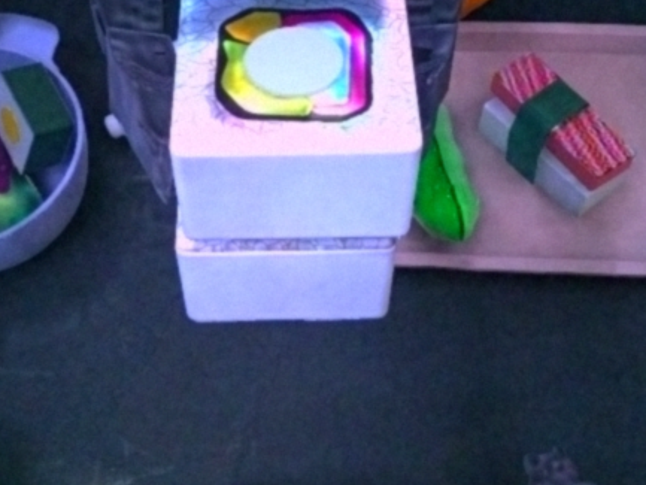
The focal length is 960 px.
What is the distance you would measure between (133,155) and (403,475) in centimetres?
21.7

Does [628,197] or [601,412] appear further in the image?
[628,197]

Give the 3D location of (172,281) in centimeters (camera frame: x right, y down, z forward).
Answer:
(-7.4, 1.9, 46.8)

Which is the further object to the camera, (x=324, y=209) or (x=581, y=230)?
(x=581, y=230)

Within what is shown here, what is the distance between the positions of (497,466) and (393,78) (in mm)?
310

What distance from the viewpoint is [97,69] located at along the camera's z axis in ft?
1.741

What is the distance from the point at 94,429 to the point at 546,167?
25.0 cm

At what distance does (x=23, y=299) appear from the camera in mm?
462

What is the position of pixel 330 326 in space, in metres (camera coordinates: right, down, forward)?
(0.004, 0.040, 0.457)

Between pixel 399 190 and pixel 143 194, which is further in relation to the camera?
pixel 143 194

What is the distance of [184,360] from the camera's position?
0.448 m

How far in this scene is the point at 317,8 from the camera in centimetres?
15.8

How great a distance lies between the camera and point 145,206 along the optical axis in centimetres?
48.8

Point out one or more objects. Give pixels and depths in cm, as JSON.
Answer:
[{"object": "green toy pea pod", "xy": [458, 172], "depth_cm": 47.0}]

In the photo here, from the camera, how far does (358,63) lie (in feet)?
0.493

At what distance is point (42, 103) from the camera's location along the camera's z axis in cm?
44.0

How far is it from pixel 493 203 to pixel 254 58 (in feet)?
1.147

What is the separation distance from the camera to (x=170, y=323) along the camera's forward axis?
0.457 metres
